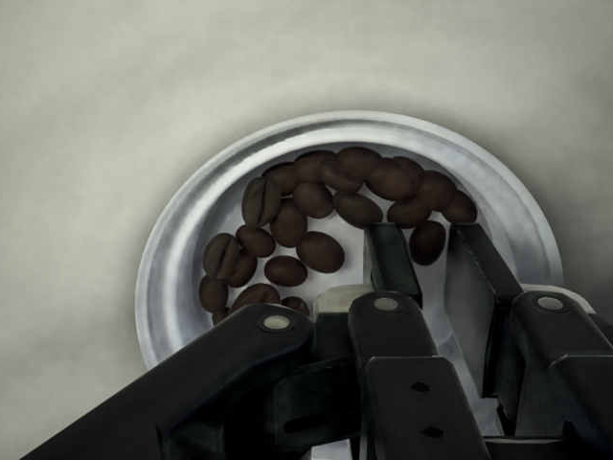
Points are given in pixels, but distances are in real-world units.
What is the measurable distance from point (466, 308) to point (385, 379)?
2.30 inches

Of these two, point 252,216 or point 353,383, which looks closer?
point 353,383

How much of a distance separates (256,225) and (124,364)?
5.7 centimetres

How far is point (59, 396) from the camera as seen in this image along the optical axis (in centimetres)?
19.4

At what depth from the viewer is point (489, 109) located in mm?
167

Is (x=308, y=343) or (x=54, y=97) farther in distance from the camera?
(x=54, y=97)

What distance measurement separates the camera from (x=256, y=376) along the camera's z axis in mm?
109

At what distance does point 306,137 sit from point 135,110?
0.040 meters

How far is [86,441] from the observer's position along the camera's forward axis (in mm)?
90

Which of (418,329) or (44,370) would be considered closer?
(418,329)

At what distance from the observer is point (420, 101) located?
0.545ft

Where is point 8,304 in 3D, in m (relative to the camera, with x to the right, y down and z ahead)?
(-0.073, 0.018, 0.184)

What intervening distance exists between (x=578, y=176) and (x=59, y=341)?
13.1 cm

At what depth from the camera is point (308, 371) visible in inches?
4.58

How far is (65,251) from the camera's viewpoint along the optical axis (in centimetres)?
17.9

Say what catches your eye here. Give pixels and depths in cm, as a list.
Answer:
- coffee bean (432, 233): 16.9 cm

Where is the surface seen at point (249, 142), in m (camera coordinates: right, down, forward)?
(-0.011, -0.017, 0.150)

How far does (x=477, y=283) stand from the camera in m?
0.142
